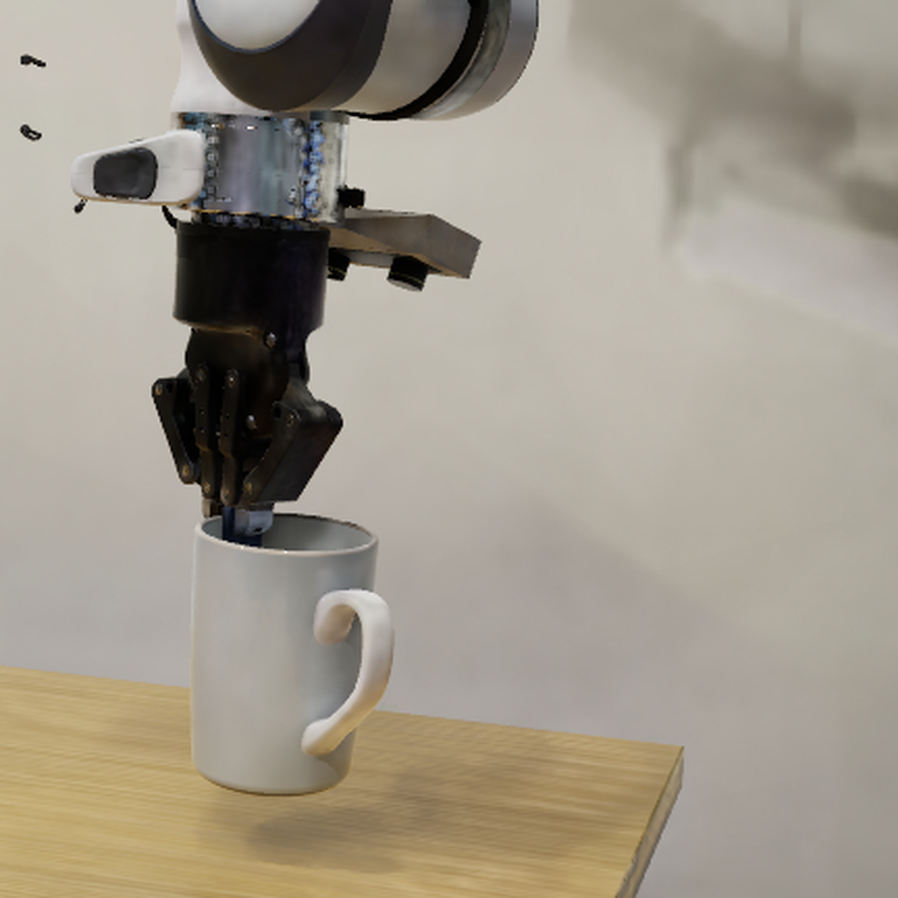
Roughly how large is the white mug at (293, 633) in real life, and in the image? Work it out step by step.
Real size: about 14.5 cm
Edge pixels: (293, 513), (293, 796)
Apparent size = 796 - 513 = 283 px
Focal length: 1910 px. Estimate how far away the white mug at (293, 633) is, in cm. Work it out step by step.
Distance from the camera = focal length * real size / apparent size = 1910 * 14.5 / 283 = 97.9 cm
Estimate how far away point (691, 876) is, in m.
1.32
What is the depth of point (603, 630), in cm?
131.4
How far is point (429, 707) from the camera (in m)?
1.35
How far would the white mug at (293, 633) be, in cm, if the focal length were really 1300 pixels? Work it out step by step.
Distance from the camera = focal length * real size / apparent size = 1300 * 14.5 / 283 = 66.6 cm
